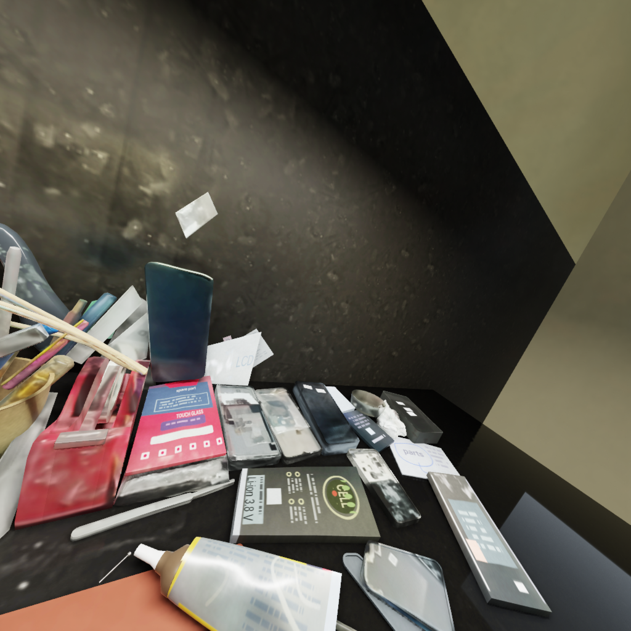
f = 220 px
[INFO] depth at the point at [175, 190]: 33 centimeters
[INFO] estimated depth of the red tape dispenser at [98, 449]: 20 centimeters
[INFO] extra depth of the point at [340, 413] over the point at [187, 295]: 15 centimeters
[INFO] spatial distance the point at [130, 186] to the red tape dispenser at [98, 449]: 33 centimeters
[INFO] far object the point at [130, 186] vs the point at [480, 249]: The point at [480, 249]
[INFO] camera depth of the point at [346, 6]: 35 centimeters
